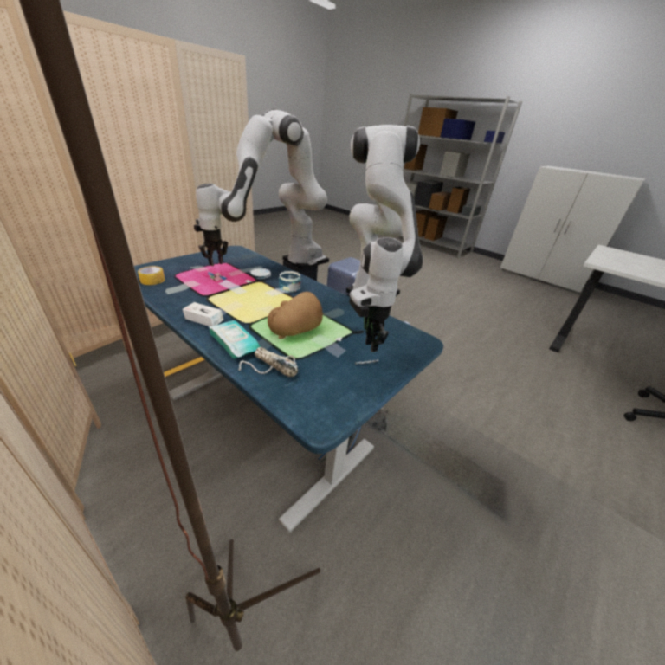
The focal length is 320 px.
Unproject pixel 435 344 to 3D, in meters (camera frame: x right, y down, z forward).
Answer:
(0.391, 0.045, 1.214)

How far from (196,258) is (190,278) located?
267 millimetres

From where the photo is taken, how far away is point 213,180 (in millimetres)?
2133

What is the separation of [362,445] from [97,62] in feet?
7.30

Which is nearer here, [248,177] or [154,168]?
[248,177]

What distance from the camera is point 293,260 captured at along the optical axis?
1740 mm

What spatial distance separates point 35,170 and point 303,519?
6.451 ft

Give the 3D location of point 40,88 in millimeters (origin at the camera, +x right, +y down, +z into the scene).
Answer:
(-1259, -1050, 1373)

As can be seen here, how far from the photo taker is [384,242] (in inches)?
33.40

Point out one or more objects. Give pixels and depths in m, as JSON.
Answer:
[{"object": "yellow mat", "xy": [248, 306], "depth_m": 1.325}, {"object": "pink mat", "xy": [210, 287], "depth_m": 1.440}, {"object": "brown plush toy", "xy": [296, 318], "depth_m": 1.116}, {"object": "teal wet wipes pack", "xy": [232, 339], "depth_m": 1.052}, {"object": "small white box", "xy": [196, 311], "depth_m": 1.181}, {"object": "green mat", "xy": [306, 348], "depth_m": 1.117}]

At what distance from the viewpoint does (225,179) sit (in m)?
2.19

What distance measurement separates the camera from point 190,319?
1.20m

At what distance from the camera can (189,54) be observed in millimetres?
1750

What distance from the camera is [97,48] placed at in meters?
1.46

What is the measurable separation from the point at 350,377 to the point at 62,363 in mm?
1228

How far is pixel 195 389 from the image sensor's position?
1900mm

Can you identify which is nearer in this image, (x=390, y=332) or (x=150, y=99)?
(x=390, y=332)

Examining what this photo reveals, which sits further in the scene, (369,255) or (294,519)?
(294,519)
